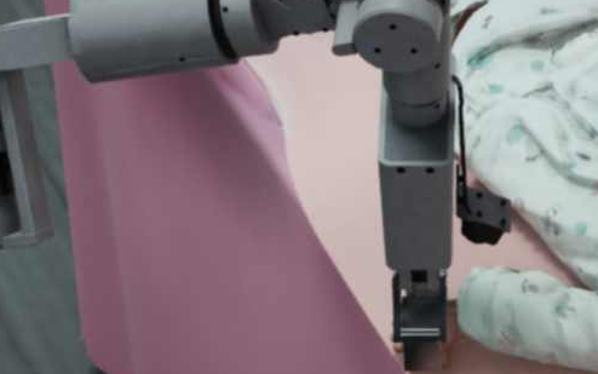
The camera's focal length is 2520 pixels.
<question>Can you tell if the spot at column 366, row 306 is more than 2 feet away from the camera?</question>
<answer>Yes.</answer>
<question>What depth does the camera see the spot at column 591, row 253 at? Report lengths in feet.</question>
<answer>~5.4 feet.</answer>
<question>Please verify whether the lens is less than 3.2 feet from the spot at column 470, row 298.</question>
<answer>No.</answer>
